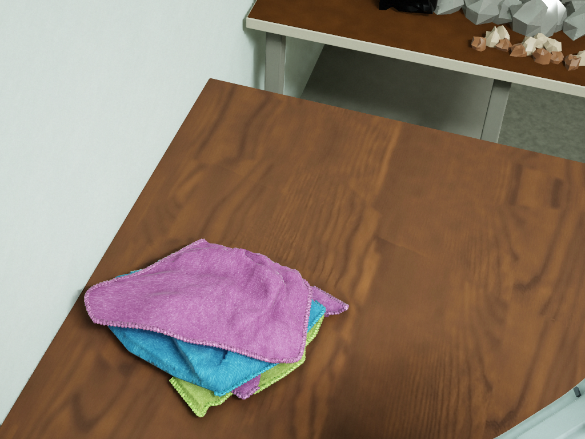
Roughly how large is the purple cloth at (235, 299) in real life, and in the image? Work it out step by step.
Actual span ≈ 23.4 cm
Edges: (124, 275), (308, 316)
Span in the image = √((308 - 124)² + (316 - 275)²) = 189 px
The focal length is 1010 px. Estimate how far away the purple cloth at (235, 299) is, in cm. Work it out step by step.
Depth = focal length × actual span / span in the image = 1010 × 23.4 / 189 = 125.0 cm
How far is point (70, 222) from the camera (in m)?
1.212
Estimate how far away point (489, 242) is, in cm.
138.8
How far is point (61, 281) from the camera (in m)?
1.229
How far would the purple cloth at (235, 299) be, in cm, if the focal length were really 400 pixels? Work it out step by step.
Depth = focal length × actual span / span in the image = 400 × 23.4 / 189 = 49.5 cm
